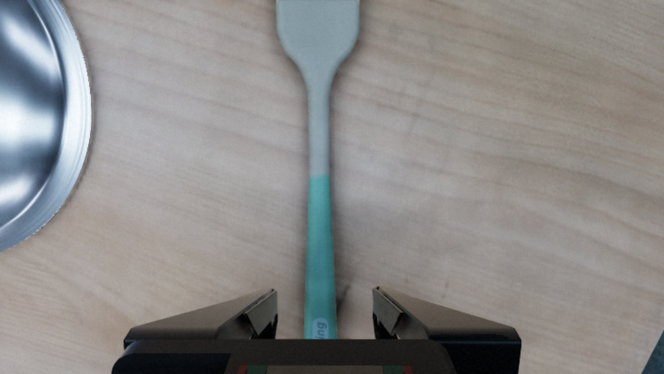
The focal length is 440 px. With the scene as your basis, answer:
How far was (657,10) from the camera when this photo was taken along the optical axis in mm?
176

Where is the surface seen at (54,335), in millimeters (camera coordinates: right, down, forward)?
(-128, 69, 202)

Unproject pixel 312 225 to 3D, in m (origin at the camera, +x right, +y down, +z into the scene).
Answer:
(-0.008, 0.016, 0.184)

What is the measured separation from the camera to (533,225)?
193mm

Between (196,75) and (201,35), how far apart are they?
0.053 feet

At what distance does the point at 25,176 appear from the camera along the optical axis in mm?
178

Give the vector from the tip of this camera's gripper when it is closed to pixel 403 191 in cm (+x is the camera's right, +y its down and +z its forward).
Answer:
(3.3, -4.6, 1.6)

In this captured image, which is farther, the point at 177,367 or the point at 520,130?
the point at 520,130

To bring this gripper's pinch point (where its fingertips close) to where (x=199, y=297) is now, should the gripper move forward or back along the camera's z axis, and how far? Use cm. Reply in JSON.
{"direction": "forward", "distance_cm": 2.5}

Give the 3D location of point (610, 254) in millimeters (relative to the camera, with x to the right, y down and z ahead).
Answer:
(125, 30, 196)

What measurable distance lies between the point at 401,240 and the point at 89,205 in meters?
0.14

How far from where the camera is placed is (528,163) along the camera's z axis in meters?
0.19

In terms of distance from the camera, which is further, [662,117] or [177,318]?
[662,117]

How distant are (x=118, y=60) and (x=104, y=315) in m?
0.11

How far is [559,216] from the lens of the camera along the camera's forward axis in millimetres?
192

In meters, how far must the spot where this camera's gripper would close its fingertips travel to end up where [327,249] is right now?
0.02

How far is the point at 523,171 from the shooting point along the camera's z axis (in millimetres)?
188

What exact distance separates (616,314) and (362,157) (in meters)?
0.14

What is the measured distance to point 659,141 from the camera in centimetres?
18.6

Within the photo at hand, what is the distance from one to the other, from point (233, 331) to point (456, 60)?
0.444 ft

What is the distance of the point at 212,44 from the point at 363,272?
0.12 m

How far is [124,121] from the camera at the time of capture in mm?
183

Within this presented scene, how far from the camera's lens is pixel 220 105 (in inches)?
7.15

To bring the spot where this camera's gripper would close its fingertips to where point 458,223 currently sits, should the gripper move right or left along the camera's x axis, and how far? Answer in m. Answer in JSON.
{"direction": "right", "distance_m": 0.058}

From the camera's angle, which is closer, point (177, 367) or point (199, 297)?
point (177, 367)
